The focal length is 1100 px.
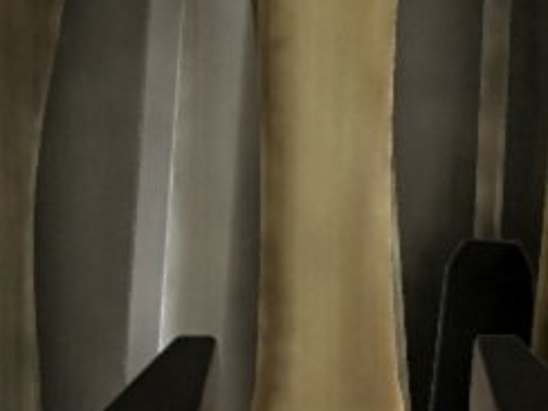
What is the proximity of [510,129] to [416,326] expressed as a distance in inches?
1.51

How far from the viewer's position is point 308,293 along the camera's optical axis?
149 millimetres

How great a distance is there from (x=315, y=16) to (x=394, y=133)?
0.172ft

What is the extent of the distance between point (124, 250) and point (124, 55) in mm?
34

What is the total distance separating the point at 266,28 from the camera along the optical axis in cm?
14.5

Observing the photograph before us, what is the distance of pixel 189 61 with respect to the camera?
0.510 feet

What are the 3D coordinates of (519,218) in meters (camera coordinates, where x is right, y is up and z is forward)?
(0.043, -0.002, 0.192)

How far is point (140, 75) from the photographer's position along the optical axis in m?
0.192

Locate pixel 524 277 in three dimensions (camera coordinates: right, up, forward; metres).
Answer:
(0.041, -0.012, 0.176)

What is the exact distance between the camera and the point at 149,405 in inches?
3.80

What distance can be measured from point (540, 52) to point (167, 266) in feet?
0.263

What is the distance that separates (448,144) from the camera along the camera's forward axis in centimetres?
19.2

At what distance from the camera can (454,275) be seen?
177 mm

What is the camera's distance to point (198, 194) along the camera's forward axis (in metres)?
0.165

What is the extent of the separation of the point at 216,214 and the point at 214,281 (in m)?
0.011

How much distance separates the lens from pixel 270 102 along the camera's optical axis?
0.145 meters

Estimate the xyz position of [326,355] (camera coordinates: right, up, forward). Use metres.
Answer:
(0.007, -0.021, 0.150)
